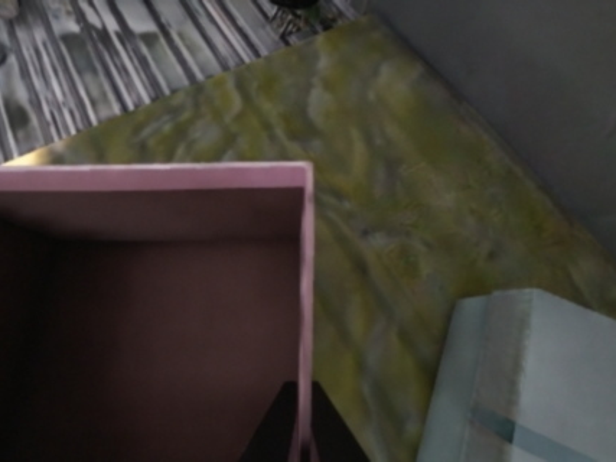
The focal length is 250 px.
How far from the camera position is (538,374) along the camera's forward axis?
0.431 ft

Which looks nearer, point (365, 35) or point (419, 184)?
point (419, 184)

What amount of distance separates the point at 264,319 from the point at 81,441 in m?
0.099

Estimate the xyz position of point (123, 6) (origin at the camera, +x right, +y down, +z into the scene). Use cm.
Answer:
(-23.4, -28.3, 30.5)

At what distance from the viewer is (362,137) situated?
260mm

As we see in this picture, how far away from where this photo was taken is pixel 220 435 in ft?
0.377

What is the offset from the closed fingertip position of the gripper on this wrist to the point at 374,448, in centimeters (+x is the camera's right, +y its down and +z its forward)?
(5.0, 10.2, 10.0)

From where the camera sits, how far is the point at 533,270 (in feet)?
0.743

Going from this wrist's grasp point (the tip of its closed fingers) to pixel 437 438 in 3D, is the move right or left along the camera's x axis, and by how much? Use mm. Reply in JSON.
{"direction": "right", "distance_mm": 88}

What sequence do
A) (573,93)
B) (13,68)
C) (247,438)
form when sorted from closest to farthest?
(247,438) → (573,93) → (13,68)

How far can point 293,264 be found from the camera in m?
0.141

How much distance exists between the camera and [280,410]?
2.57 inches

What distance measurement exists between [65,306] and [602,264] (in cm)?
40.1

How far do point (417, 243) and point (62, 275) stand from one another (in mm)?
254

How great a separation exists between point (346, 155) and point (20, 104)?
0.354m

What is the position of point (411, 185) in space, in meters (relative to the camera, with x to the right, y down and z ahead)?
(0.099, -0.044, 0.246)

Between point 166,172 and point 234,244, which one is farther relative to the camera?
point 234,244

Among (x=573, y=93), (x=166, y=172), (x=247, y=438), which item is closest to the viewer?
(x=166, y=172)

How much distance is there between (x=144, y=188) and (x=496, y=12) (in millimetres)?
308

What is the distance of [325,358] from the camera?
0.197 m

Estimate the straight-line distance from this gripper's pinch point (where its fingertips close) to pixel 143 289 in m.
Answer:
0.104

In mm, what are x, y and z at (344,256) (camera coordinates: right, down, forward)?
(31, 22, 222)

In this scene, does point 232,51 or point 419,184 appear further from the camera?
point 232,51

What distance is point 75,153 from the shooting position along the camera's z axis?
0.240 metres

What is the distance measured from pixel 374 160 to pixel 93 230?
0.751 feet

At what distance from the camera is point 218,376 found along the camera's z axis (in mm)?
122

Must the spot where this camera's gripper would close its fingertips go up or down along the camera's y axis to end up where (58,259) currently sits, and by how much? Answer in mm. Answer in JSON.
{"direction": "up", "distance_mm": 38}
